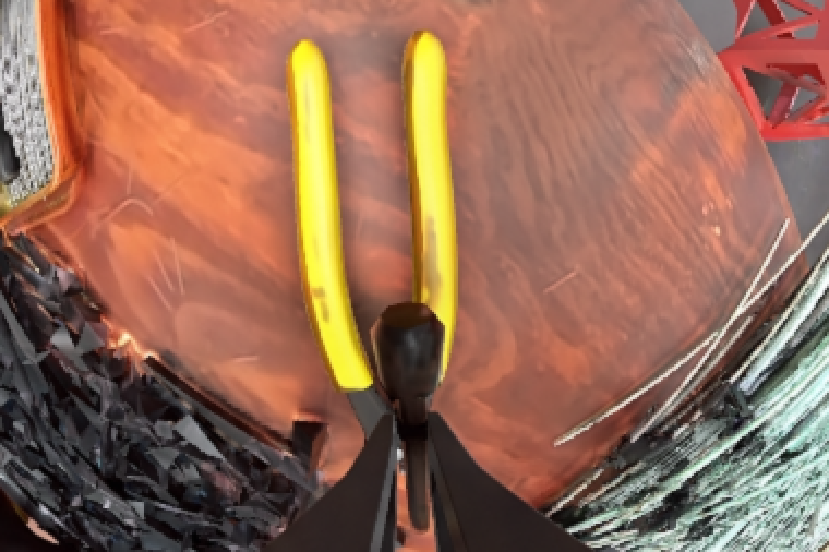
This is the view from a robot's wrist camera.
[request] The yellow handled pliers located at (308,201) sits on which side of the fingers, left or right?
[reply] left
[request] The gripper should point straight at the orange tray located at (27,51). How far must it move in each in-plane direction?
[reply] left by 16.2 centimetres and up by 12.8 centimetres
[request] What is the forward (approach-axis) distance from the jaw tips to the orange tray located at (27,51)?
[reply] 3.5 centimetres
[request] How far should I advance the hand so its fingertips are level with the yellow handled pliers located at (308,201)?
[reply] 3.3 centimetres
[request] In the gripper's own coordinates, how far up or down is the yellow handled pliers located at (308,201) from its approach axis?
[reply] up by 5.8 centimetres
